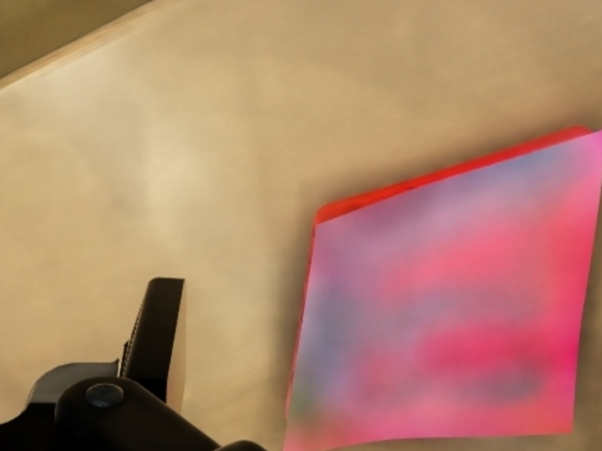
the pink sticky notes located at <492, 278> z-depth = 18.4cm
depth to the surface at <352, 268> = 18.0cm
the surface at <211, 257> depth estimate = 18.8cm
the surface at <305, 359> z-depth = 18.6cm
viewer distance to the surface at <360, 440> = 19.2cm
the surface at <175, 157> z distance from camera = 18.0cm
